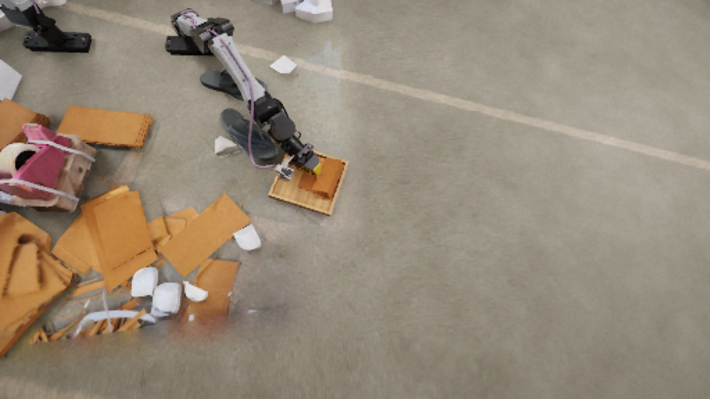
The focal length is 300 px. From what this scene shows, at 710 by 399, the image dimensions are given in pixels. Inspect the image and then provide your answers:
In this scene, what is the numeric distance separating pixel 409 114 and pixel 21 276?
1.268 meters

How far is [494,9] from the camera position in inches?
55.00

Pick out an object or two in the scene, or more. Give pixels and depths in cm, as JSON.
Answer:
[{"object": "long brown cardboard sheet", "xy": [111, 125], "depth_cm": 97.6}, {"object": "white foam offcut", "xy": [305, 11], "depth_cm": 120.9}, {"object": "pink tape dispenser", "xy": [64, 158], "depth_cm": 87.5}]

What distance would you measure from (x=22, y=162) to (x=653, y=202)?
2.043 m

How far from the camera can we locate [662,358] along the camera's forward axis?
0.948 metres

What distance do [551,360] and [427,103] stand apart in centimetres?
96.3

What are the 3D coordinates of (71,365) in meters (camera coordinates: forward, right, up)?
(0.772, -0.734, -0.429)

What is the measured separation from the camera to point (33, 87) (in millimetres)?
1012

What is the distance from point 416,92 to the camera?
1.187m

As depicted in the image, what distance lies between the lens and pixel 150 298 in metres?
0.843

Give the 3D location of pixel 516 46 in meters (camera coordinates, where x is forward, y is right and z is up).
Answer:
(1.332, 0.722, 0.685)

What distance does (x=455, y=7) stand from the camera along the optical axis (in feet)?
4.497

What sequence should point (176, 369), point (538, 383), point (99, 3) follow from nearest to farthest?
point (176, 369)
point (538, 383)
point (99, 3)

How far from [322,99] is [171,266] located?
29.71 inches

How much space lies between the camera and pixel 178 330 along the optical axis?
0.824m

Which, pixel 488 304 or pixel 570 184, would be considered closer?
pixel 488 304

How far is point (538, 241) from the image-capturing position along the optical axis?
1033 millimetres

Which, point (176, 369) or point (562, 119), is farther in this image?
point (562, 119)
